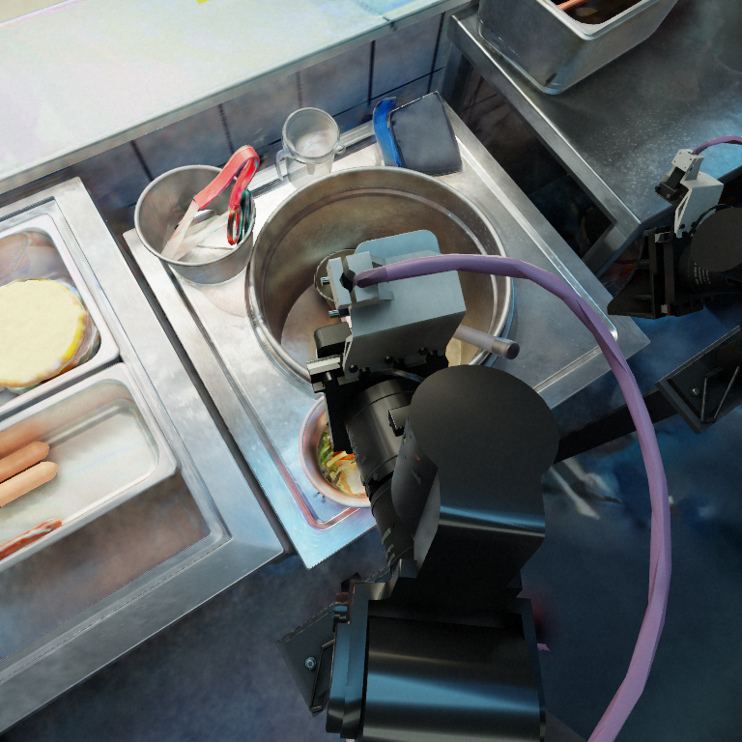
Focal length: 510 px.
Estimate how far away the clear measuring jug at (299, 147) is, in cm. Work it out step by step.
True span ~ 11.5 cm
Endpoints: (274, 160), (338, 129)
Span in the image = sqrt((338 - 274)**2 + (160 - 129)**2) = 71 px
Distance from the camera = focal length * true span / span in the image = 510 * 11.5 / 71 = 82.6 cm
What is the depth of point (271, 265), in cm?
88.7
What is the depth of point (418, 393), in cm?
19.8
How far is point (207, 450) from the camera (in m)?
0.647
